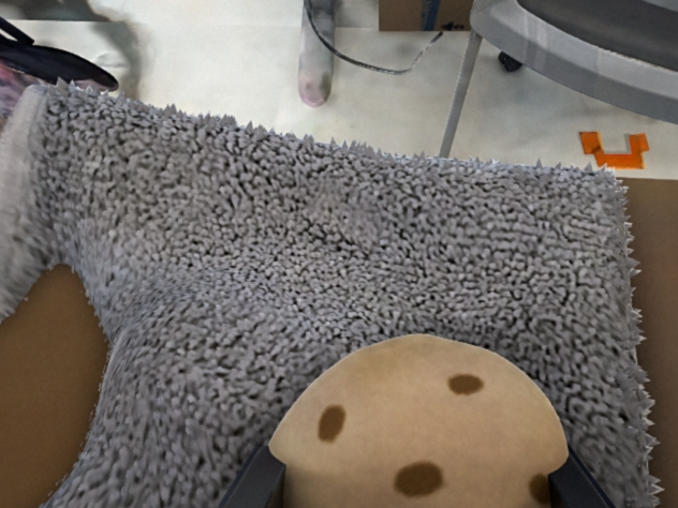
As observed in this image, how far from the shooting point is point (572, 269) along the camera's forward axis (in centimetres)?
11.9

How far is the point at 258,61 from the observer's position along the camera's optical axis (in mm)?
1357

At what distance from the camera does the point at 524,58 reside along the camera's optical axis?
71.7 cm

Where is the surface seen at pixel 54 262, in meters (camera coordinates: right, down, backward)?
(-0.078, 0.002, -0.156)

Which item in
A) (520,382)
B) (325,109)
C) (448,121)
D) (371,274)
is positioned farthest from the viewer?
(325,109)

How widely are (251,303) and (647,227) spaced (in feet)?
0.376

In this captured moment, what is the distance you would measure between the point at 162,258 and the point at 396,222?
61mm

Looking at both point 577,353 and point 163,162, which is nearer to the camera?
point 577,353

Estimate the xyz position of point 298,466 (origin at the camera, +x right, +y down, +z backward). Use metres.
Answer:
(-0.006, 0.034, -0.086)

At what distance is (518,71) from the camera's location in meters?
1.288

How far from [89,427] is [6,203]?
0.064m

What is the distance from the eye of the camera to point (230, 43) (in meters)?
1.393

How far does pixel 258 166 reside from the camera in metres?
0.145

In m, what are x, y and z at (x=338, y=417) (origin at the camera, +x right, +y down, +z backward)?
(0.000, 0.026, -0.087)

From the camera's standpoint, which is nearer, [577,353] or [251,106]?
[577,353]

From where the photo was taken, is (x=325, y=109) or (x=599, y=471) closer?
(x=599, y=471)

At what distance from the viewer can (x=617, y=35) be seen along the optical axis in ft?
2.268

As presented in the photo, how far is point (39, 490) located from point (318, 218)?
0.291 feet

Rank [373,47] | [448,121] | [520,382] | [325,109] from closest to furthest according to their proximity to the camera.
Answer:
[520,382]
[448,121]
[325,109]
[373,47]

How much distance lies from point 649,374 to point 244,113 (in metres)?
1.249

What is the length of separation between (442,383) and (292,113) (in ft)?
4.083

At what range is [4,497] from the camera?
0.424 feet

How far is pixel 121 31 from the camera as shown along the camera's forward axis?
1.436 metres
